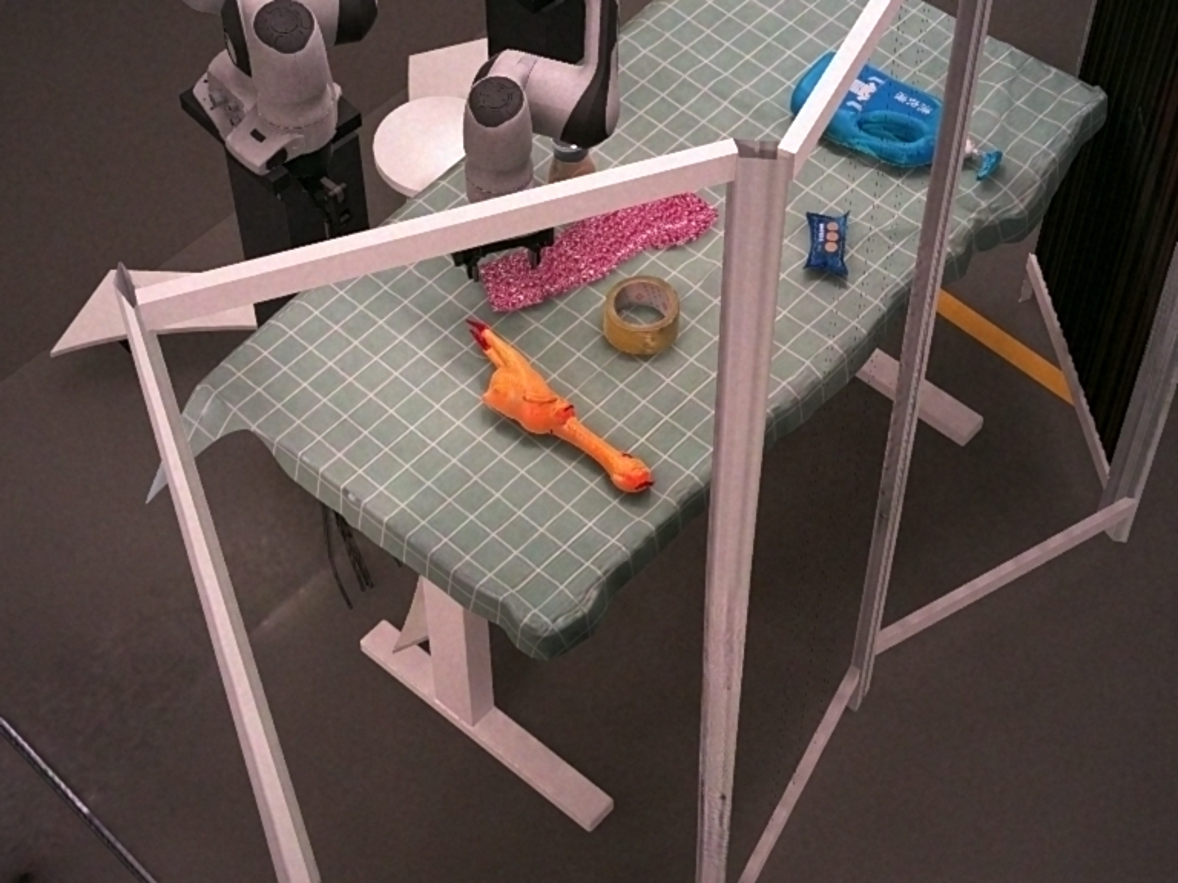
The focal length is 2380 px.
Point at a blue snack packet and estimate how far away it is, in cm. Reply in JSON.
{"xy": [830, 250], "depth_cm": 323.2}
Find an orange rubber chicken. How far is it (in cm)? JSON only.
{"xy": [536, 410], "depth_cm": 305.1}
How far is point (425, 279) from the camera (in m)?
3.24
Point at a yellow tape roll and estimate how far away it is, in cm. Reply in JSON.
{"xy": [634, 334], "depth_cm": 313.2}
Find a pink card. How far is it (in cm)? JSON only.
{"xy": [510, 281], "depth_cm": 322.6}
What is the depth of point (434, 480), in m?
3.05
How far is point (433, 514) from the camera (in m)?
3.02
